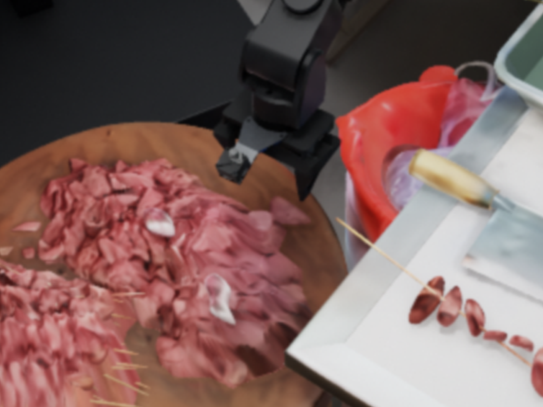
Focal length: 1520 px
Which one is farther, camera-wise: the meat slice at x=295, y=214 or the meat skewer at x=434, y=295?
The meat slice
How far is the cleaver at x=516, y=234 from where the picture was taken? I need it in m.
1.53 meters
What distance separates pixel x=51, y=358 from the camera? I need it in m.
1.57 meters
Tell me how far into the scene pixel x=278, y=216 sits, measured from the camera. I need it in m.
1.74 meters
